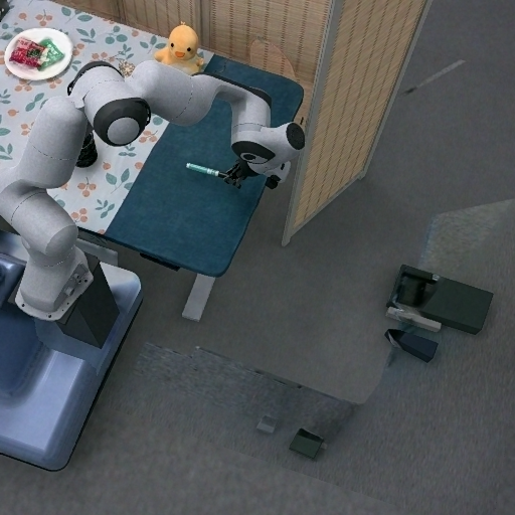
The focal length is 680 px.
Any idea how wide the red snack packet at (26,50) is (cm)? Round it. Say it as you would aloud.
eleven centimetres
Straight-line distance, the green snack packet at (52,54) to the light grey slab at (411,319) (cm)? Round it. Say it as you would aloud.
one hundred sixty centimetres
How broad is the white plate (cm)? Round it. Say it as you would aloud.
twenty-one centimetres
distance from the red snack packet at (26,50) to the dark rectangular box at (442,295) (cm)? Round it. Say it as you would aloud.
one hundred seventy-three centimetres
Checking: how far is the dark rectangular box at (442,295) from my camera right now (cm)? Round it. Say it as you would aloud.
two hundred sixty-seven centimetres
